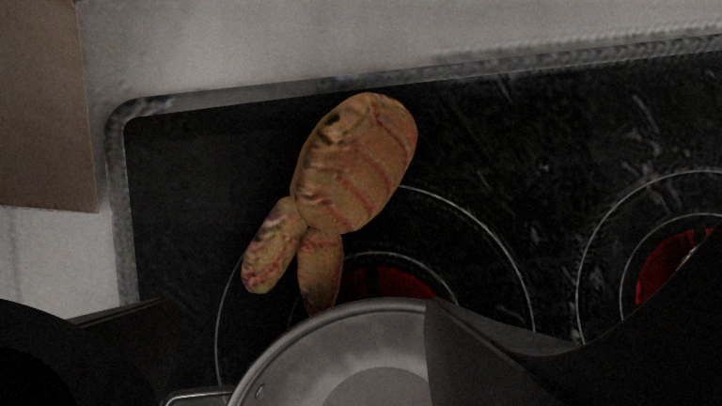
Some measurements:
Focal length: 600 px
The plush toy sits 6.1cm from the gripper's fingertips.
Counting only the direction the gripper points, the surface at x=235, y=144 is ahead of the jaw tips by 7.8cm.
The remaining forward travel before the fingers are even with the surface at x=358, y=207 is 5.3cm.
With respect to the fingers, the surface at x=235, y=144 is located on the left.
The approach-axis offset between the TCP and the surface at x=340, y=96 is 9.1cm.
